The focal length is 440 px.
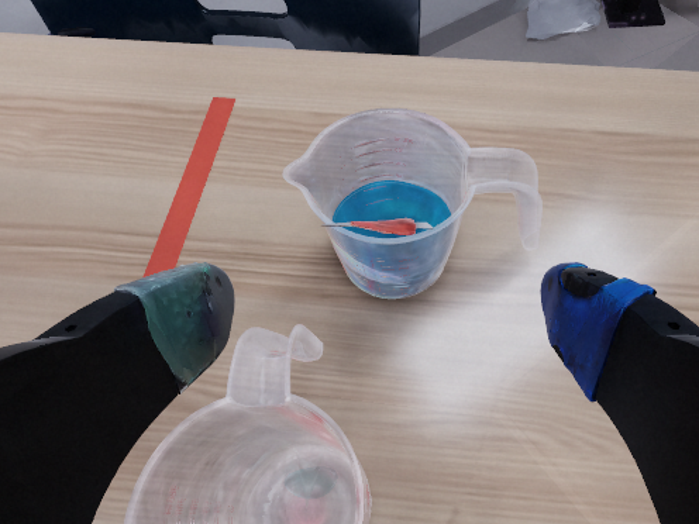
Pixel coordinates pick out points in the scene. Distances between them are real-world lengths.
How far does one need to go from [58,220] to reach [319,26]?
1.212 ft

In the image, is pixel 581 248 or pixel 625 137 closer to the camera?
pixel 581 248

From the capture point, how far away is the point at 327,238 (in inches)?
13.05

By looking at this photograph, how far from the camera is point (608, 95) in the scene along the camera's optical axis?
0.355 metres

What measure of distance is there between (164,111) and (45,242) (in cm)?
13.9

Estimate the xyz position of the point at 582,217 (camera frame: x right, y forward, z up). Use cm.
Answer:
(17.3, 30.5, 3.2)

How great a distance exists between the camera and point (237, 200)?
1.183ft

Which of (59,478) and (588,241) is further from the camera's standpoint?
(588,241)

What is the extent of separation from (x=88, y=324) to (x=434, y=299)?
0.748 ft

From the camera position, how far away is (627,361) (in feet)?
0.266

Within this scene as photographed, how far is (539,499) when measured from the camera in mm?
225

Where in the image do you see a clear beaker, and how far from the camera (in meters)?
(396, 158), 0.291 meters

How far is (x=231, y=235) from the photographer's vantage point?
34.6cm

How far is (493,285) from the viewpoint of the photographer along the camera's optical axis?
29.2 cm

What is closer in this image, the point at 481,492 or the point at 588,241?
the point at 481,492

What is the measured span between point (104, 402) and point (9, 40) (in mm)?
521

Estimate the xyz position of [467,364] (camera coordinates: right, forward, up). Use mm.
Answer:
(77, 269, -67)

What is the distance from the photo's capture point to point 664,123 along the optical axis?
1.091 ft
